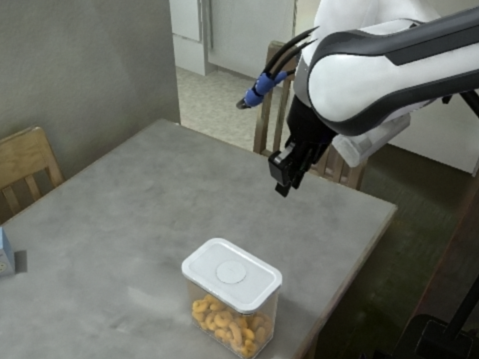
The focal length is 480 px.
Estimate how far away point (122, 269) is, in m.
1.041
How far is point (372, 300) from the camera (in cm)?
191.7
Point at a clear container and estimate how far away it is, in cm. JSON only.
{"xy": [251, 336], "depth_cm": 82.2}
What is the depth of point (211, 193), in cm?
122.4
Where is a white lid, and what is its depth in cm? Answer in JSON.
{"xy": [210, 266], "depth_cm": 83.0}
